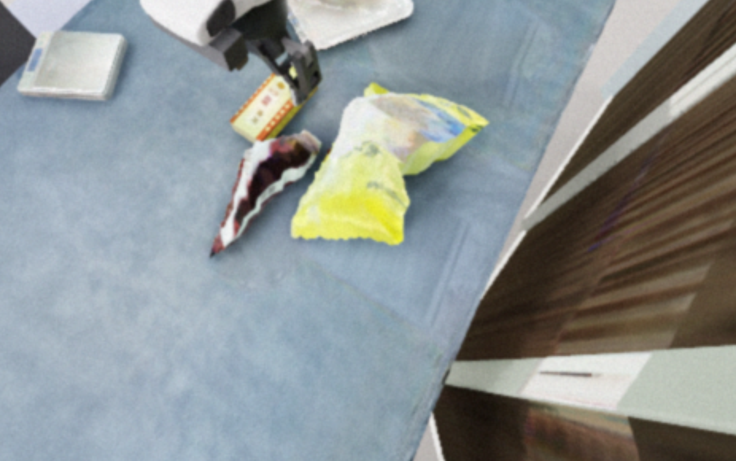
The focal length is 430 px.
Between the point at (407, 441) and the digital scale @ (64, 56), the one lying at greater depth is the digital scale @ (64, 56).
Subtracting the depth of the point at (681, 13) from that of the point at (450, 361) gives -620mm.
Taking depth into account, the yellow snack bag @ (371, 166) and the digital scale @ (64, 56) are 470mm apart.
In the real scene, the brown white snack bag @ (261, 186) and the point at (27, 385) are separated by 330mm, point to point.
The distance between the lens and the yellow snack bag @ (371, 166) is 473mm.
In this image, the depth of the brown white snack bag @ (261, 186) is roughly 503mm.
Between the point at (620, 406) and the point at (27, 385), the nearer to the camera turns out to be the point at (620, 406).
